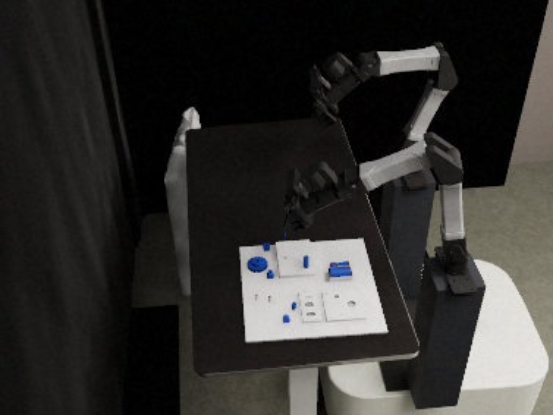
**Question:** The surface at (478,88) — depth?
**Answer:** 344 cm

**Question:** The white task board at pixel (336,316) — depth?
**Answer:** 194 cm

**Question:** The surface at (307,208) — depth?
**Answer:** 195 cm

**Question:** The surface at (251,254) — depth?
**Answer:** 215 cm

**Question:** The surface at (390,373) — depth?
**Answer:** 250 cm

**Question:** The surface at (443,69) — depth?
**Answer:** 219 cm

